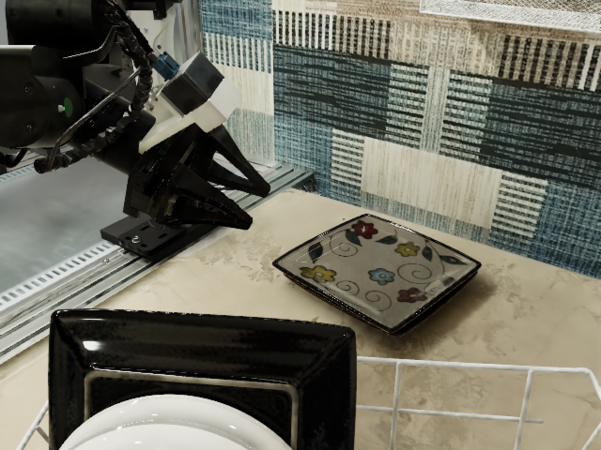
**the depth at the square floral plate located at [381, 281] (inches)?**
28.8 inches

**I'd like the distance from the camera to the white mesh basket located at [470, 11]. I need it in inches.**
27.8 inches

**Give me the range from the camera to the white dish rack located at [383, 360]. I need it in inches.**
18.8 inches

